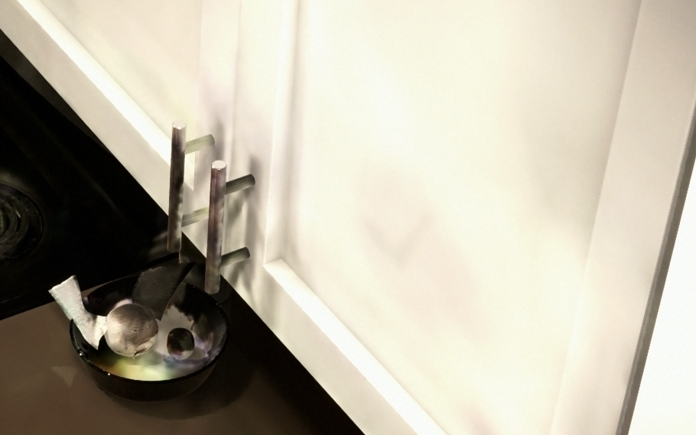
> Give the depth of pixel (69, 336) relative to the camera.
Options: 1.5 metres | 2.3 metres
2.3 metres
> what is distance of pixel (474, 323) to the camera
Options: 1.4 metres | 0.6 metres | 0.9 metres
1.4 metres
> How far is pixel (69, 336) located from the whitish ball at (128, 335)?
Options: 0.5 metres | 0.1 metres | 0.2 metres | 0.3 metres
0.1 metres
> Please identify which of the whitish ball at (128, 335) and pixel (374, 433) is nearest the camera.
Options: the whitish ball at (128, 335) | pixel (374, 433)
pixel (374, 433)
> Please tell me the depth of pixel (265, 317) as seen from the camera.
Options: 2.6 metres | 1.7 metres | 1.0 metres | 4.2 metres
1.7 metres
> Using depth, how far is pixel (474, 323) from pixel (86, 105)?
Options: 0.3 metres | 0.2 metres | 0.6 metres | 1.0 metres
0.6 metres
